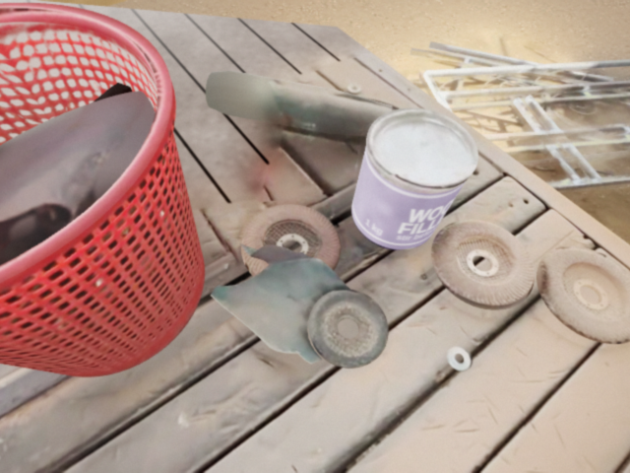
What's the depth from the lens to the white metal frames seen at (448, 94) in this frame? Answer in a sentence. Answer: From the viewpoint of this photo, the white metal frames seen at (448, 94) are 1583 mm away.
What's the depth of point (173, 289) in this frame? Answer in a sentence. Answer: From the viewpoint of this photo, point (173, 289) is 302 mm away.
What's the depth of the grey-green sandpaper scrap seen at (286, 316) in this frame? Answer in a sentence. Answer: From the viewpoint of this photo, the grey-green sandpaper scrap seen at (286, 316) is 381 mm away.
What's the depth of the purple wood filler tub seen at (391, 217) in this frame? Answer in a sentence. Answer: From the viewpoint of this photo, the purple wood filler tub seen at (391, 217) is 387 mm away.
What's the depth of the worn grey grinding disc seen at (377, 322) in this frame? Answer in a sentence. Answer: From the viewpoint of this photo, the worn grey grinding disc seen at (377, 322) is 380 mm away.
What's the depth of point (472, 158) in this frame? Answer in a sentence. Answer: From the viewpoint of this photo, point (472, 158) is 360 mm away.
